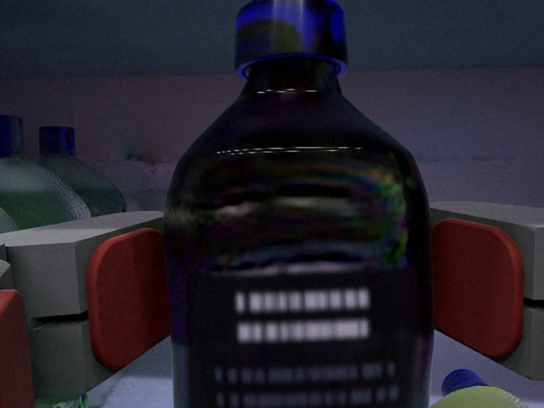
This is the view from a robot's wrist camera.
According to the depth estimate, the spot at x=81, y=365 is 110 mm from the camera.
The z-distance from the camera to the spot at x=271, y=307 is 118 mm.
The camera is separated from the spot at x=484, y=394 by 310 mm.
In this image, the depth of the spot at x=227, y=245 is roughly 120 mm.
